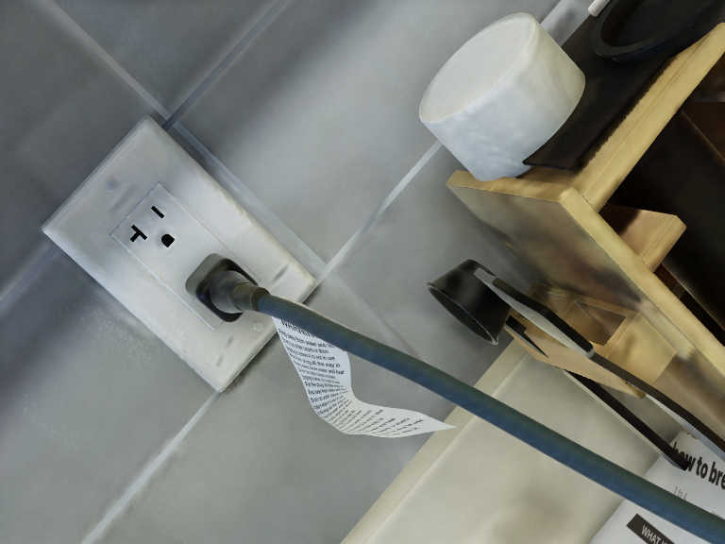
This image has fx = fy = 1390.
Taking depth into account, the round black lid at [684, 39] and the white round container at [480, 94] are 8.7 centimetres apart.
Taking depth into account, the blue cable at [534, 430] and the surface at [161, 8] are 27.6 centimetres apart.
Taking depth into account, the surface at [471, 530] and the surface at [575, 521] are 5.8 centimetres apart.
